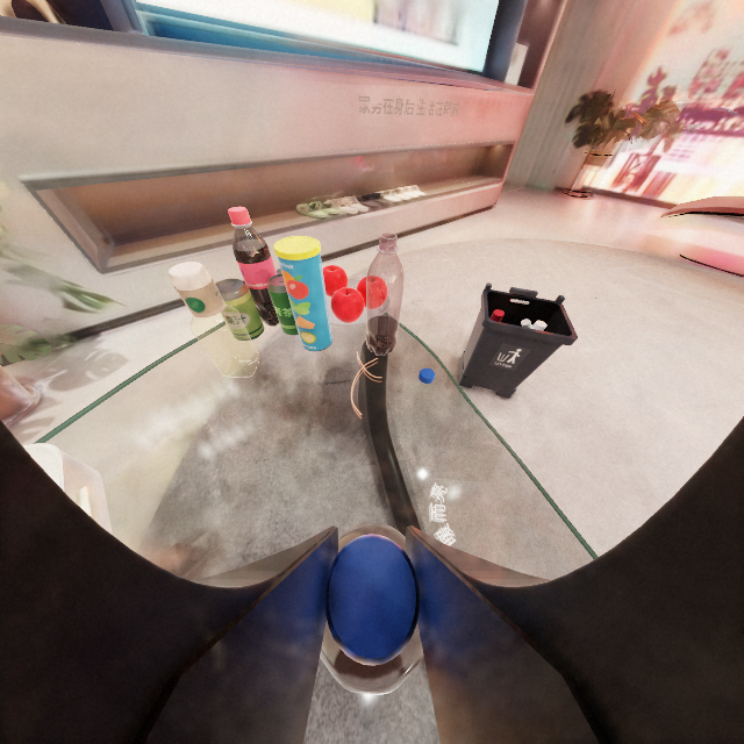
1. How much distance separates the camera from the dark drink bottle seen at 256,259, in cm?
Close to 43.0 centimeters.
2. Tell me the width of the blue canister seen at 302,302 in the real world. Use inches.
My estimate is 2.5 inches.
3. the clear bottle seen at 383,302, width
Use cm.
Around 6.1 centimeters, I'd say.
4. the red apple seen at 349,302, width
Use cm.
Close to 7.5 centimeters.
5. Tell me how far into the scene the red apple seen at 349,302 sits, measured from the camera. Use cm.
Around 50.0 centimeters.
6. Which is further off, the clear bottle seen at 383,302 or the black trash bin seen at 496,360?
My answer is the black trash bin.
